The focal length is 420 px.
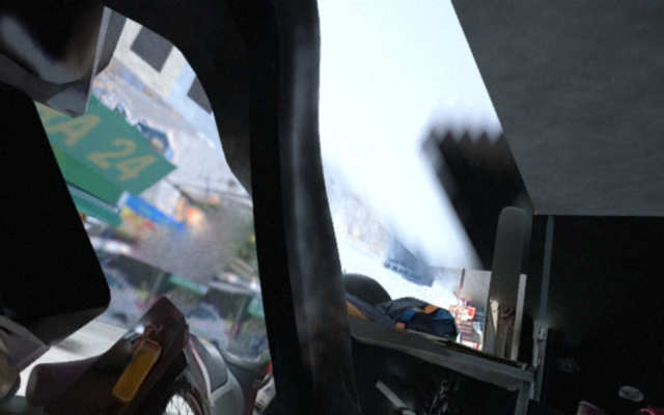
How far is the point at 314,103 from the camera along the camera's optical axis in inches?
4.65

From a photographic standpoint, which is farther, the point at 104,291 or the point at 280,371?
the point at 104,291

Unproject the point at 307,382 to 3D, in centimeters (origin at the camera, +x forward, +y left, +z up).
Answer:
(7.7, 0.4, -3.2)

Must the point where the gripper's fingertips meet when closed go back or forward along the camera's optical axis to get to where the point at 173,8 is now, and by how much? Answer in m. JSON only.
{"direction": "forward", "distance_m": 0.053}

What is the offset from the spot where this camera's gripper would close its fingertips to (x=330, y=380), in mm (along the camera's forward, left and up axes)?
(11, -5, 2)

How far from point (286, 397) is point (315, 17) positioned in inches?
3.62

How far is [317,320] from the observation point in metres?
0.11

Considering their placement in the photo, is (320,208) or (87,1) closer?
(320,208)

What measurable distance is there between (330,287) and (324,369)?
0.076 ft

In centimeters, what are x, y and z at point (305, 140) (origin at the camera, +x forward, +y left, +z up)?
(11.1, 0.7, 1.8)

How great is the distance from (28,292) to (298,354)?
0.688ft

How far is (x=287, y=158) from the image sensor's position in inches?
3.45

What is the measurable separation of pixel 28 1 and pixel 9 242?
0.18m

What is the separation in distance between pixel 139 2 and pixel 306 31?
0.329 ft

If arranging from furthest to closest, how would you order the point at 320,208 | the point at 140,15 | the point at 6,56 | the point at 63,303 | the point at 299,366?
the point at 6,56, the point at 63,303, the point at 140,15, the point at 320,208, the point at 299,366

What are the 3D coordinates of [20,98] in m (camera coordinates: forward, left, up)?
(0.288, 0.213, 0.075)

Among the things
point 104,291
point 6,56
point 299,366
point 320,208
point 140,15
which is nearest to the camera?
point 299,366

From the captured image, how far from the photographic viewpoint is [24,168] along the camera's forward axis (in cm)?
26.0

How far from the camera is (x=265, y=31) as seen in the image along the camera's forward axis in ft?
0.29

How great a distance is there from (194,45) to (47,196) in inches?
6.19

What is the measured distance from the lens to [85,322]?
0.829 ft

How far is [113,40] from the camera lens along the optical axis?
0.37 meters

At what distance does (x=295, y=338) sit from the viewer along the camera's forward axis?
78 mm

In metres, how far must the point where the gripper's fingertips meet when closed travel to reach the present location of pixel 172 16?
0.15

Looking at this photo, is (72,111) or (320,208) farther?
(72,111)

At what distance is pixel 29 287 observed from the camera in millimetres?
222
